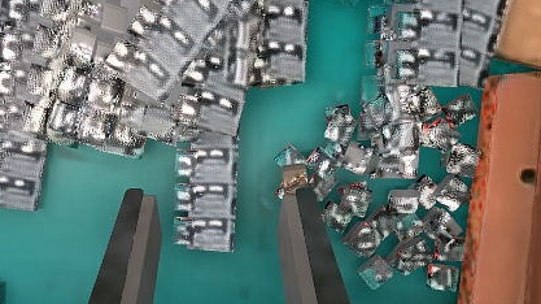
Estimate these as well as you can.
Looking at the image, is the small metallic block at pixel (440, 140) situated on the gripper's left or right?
Right.
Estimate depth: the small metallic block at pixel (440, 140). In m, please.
0.111 m.
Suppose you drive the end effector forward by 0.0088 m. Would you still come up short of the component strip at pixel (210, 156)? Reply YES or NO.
YES.
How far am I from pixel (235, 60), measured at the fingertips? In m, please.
0.043 m.
